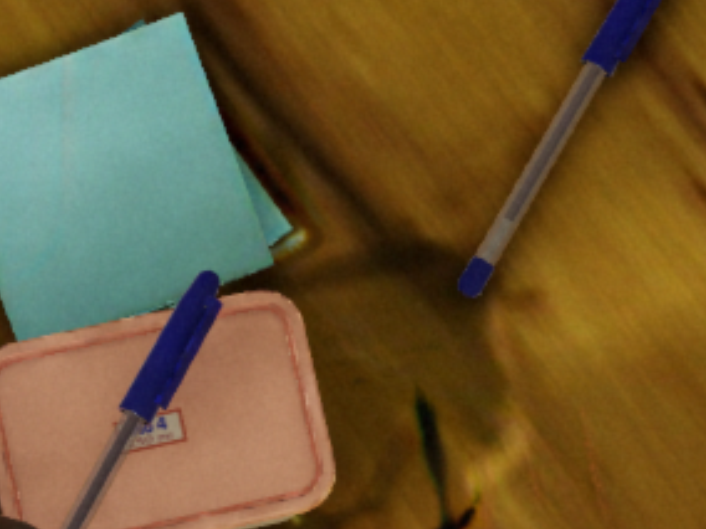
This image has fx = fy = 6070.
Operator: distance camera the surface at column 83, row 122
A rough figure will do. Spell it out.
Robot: seven feet
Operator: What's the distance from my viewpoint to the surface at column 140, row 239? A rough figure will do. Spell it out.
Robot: seven feet
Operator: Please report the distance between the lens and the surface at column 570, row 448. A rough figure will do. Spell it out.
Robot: seven feet
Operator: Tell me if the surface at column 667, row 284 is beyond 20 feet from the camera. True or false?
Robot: false
